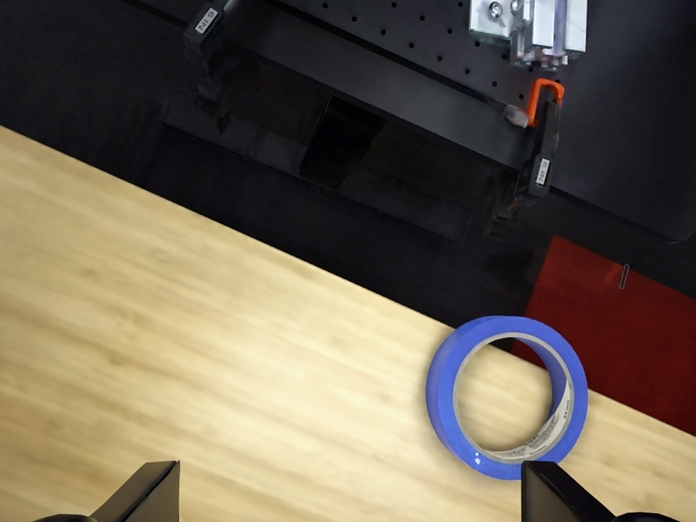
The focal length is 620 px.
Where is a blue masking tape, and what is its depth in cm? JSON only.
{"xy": [571, 408], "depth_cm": 40.0}
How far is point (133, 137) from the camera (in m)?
1.196
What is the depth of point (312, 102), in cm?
125.8
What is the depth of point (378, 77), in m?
0.514
